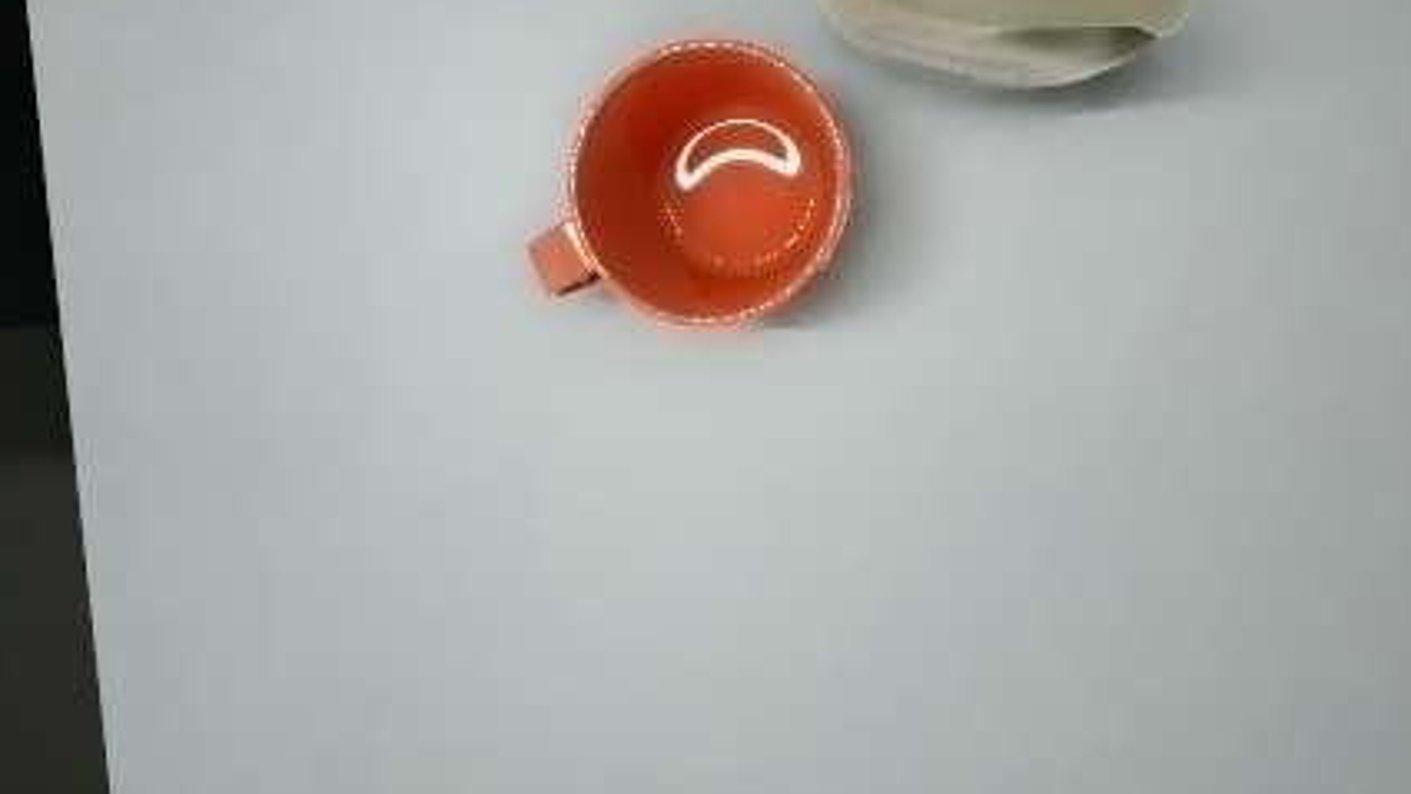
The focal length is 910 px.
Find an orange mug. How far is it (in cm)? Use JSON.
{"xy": [728, 194], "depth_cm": 22.1}
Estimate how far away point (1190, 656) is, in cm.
19.5
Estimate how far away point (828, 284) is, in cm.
21.7
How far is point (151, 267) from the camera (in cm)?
28.8
